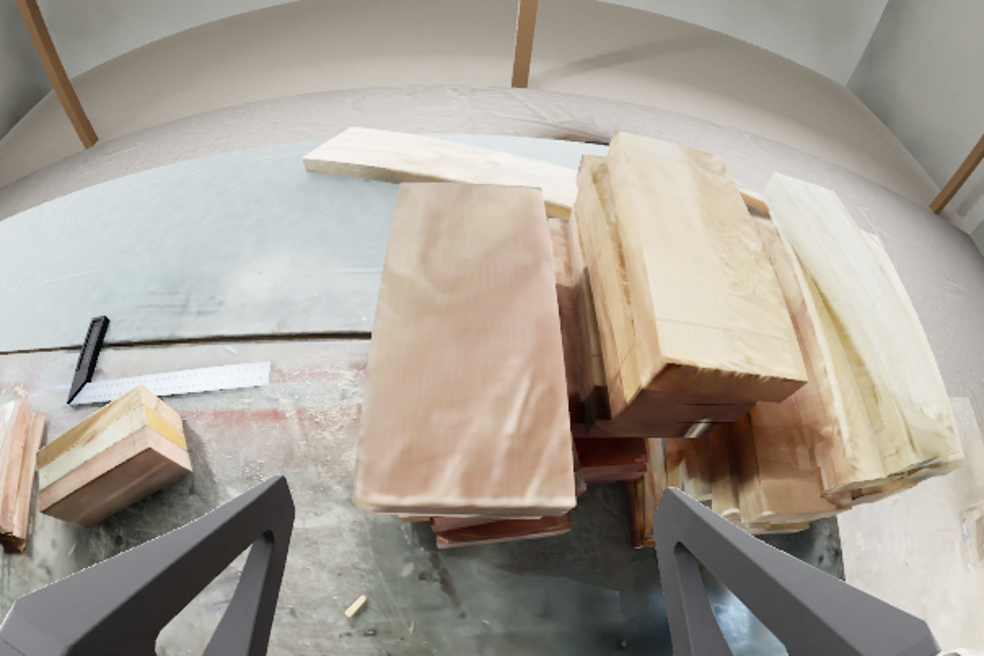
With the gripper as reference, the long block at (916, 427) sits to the right.
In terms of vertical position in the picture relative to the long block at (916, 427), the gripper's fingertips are further down.
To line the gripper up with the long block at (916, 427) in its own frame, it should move 0.275 m right and 0.032 m down.
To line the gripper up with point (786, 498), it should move 0.178 m right and 0.081 m down.
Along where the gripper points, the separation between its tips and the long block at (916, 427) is 0.062 m.
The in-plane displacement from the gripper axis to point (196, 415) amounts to 0.319 m left and 0.152 m down.
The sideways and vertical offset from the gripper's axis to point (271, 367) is 0.234 m left and 0.121 m down.
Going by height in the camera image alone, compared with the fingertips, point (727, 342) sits higher.
